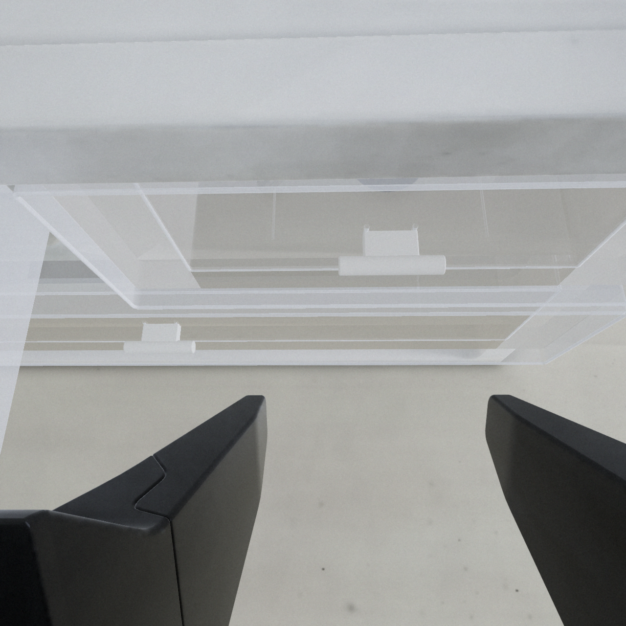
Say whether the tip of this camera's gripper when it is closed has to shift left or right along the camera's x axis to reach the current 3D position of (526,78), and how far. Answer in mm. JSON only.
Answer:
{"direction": "right", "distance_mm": 24}

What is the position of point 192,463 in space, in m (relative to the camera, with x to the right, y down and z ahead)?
(-0.017, 0.021, 0.071)

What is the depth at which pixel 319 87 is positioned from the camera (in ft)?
0.294

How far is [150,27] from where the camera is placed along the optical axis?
10.0cm

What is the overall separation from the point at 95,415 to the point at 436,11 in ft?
0.947

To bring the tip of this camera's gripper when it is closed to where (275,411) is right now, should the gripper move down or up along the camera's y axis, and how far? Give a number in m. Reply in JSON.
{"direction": "down", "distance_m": 0.037}

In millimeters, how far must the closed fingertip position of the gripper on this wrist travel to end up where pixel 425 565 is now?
205

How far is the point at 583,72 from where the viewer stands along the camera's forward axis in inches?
3.48

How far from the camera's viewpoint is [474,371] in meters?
0.309

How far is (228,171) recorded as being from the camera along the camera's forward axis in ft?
0.332

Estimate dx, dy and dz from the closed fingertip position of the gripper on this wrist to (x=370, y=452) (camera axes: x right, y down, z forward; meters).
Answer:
(0.020, 0.059, 0.186)

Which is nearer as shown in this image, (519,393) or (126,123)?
(126,123)

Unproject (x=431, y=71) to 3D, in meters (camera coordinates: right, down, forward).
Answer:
(0.021, -0.043, 0.090)

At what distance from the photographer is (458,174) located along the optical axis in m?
0.102

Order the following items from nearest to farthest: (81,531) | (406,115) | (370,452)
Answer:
(81,531), (406,115), (370,452)

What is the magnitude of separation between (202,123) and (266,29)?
0.087ft

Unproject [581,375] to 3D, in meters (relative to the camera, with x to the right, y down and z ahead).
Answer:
(0.163, 0.038, 0.306)

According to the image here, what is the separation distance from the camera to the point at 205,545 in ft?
0.224

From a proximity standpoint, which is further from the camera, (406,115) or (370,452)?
(370,452)

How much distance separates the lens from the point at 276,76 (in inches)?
3.57

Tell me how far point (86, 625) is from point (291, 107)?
3.11 inches

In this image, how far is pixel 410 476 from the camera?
28.9 cm

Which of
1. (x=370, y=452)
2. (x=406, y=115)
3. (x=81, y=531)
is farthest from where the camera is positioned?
(x=370, y=452)

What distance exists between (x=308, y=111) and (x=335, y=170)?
0.015 metres

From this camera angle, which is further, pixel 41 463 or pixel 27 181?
pixel 41 463

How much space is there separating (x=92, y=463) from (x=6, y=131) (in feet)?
0.826

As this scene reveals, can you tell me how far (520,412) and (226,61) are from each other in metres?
0.084
